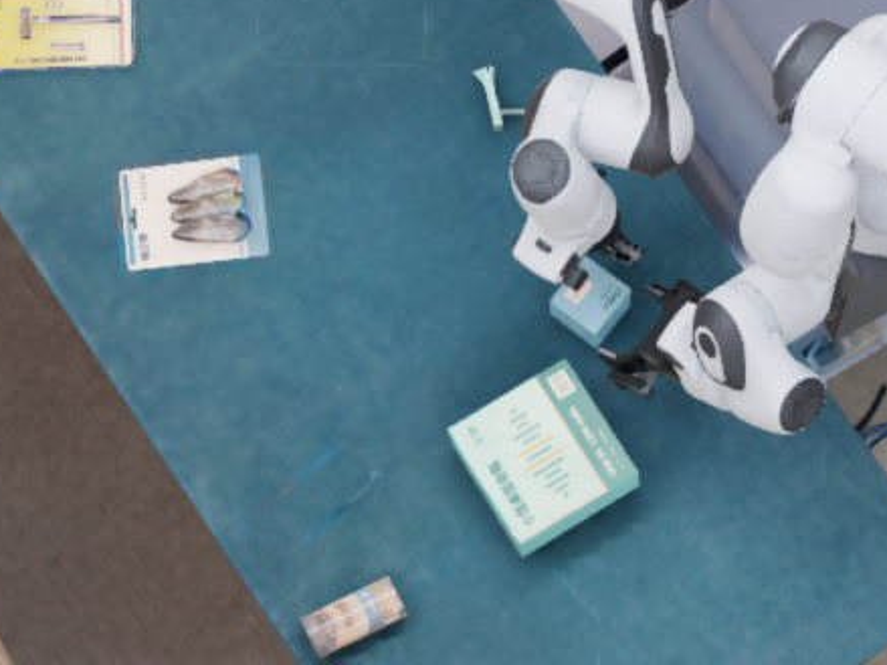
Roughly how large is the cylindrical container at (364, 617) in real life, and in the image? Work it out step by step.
Actual size ≈ 10.0 cm
Edges: (321, 633), (397, 594)
Apparent size = √((397 − 321)² + (633 − 594)²) = 85 px
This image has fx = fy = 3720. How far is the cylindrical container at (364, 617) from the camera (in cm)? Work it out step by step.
Distance from the camera = focal length × actual size / apparent size = 3720 × 10.0 / 85 = 437.6 cm
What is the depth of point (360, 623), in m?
4.38
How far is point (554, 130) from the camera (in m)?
4.11
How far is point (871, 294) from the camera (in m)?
4.68
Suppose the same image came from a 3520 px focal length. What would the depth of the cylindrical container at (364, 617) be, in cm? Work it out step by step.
Distance from the camera = focal length × actual size / apparent size = 3520 × 10.0 / 85 = 414.1 cm
